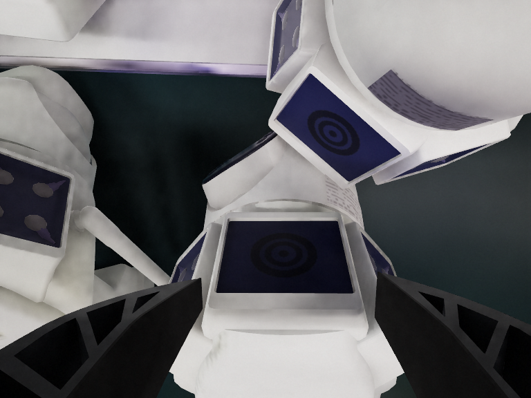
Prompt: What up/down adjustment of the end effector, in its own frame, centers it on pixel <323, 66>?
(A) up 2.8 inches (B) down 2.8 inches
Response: A

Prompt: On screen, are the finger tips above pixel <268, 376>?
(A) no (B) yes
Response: B

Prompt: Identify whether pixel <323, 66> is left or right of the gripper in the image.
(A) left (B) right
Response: B

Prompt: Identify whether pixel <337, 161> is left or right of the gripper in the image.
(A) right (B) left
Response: A

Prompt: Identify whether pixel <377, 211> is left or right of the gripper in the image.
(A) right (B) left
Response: A

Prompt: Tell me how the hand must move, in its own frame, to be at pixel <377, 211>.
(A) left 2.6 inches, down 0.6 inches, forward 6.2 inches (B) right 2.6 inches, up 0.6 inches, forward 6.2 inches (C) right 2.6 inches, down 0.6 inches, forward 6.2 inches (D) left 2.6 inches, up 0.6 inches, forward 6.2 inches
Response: C

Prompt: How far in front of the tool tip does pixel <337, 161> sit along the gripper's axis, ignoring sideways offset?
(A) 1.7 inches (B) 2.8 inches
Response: B

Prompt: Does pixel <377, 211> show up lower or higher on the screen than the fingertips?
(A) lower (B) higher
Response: B

